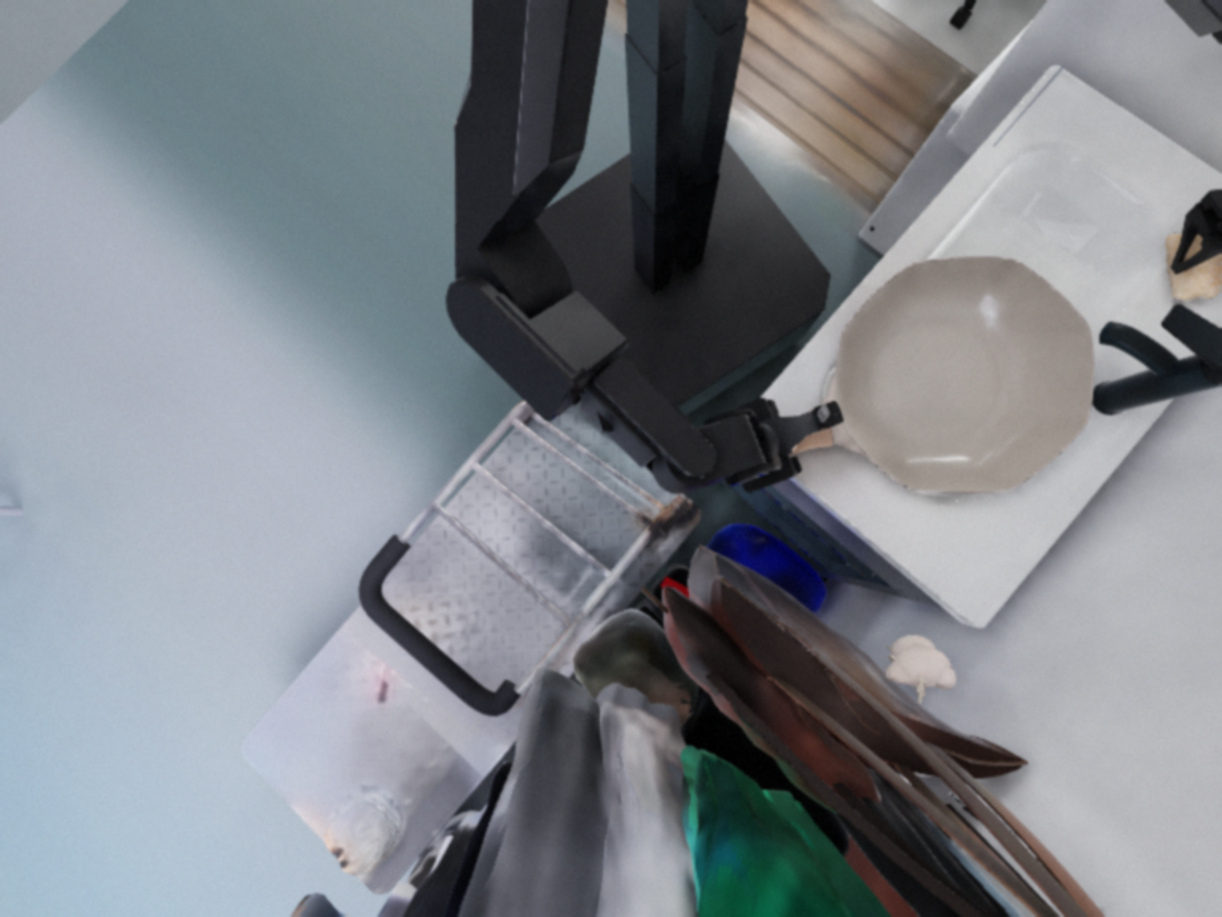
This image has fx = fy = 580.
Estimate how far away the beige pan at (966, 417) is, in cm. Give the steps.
Physical size ≈ 31.3 cm
Opposite edges: (923, 491), (991, 256)
Apparent size = √((991 − 923)² + (491 − 256)²) = 245 px
Distance from the camera = focal length × physical size / apparent size = 580 × 31.3 / 245 = 74.1 cm
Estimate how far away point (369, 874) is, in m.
1.319
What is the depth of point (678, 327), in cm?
139.1
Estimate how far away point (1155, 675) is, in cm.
53.1
